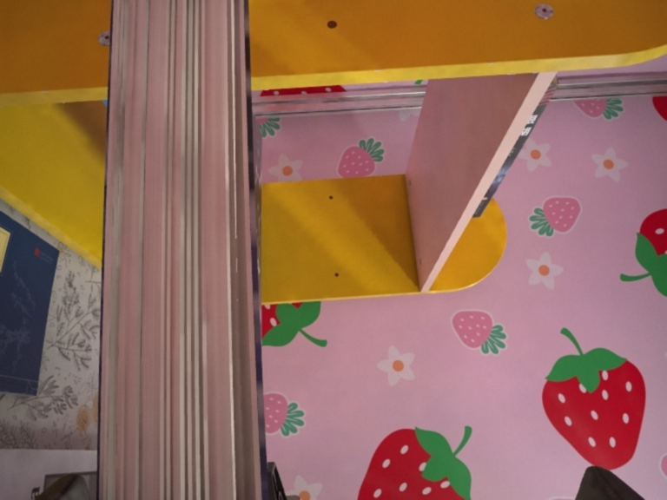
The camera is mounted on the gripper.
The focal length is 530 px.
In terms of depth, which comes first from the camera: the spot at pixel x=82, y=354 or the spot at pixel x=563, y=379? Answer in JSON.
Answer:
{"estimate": "spot at pixel x=82, y=354"}
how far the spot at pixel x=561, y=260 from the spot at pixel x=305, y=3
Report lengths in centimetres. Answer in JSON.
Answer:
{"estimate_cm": 73.3}
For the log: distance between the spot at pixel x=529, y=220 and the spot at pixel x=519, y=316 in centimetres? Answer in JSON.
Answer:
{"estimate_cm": 16.9}
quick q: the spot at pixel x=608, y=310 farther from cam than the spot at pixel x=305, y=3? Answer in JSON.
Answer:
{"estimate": true}
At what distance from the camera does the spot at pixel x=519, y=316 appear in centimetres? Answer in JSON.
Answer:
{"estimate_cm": 88.8}
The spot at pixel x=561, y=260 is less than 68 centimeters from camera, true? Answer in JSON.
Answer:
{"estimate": false}
